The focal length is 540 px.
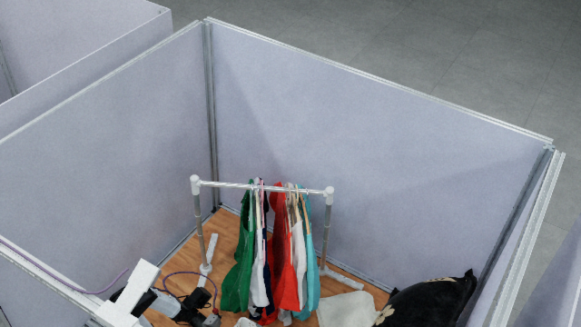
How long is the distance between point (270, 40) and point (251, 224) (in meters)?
0.649

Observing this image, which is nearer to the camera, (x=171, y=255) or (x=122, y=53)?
(x=122, y=53)

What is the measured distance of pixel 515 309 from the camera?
3.118 m

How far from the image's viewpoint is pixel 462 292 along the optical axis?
1.922 meters

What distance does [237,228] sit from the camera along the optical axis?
2.470 metres

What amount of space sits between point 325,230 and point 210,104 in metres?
0.680

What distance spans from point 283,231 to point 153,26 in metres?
0.892

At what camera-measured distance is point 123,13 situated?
2.193m

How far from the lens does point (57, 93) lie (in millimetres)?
1730

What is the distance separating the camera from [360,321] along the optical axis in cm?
212.3

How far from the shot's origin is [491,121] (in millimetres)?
1615

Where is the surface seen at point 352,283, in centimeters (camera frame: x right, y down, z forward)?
(25.9, 50.0, 226.1)

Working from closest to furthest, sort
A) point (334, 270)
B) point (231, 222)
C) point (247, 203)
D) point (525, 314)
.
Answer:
1. point (525, 314)
2. point (247, 203)
3. point (334, 270)
4. point (231, 222)

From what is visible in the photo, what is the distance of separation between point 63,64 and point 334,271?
1635 millimetres

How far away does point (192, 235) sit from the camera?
248.6cm

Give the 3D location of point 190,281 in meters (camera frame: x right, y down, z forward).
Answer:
(-0.415, 0.486, 2.248)

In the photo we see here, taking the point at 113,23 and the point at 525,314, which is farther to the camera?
the point at 113,23
